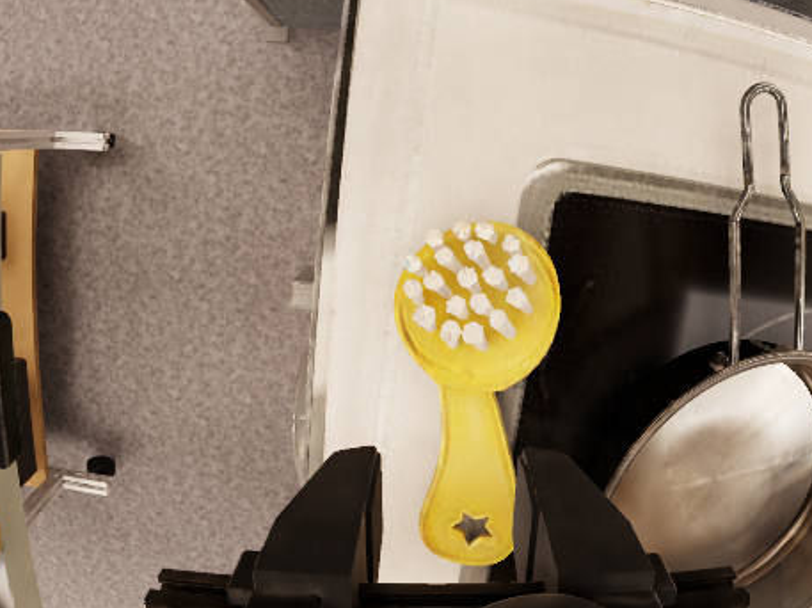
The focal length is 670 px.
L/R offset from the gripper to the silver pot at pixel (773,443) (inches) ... right: 4.0
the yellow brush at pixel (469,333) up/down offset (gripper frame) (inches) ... up: 1.3
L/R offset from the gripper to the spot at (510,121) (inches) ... right: 0.7
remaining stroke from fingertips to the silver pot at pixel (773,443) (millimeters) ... 41
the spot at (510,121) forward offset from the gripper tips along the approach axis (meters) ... 0.039
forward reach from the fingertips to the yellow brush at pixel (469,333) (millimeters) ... 11
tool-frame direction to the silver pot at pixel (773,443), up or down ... down
